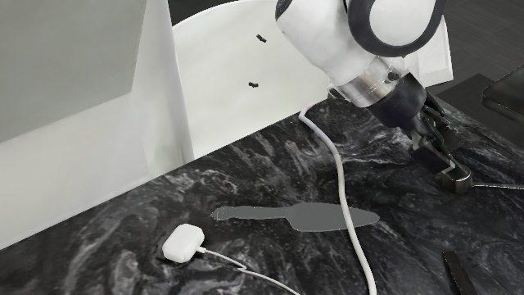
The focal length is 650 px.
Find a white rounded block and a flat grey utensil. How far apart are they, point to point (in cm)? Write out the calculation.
White rounded block: at (187, 239), depth ≈ 88.3 cm
Flat grey utensil: at (317, 215), depth ≈ 92.7 cm
Gap in the image plane ≈ 18.2 cm
Depth gap = 92.7 − 88.3 = 4.4 cm
Total distance = √(gap in the image plane² + depth gap²) = √(18.2² + 4.4²) = 18.7 cm
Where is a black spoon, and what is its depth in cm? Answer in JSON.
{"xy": [454, 270], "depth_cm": 82.8}
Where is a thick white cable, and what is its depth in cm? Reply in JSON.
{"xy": [353, 233], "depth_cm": 88.5}
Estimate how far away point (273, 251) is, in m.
0.884
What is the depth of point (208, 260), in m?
0.879
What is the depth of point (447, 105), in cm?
111.6
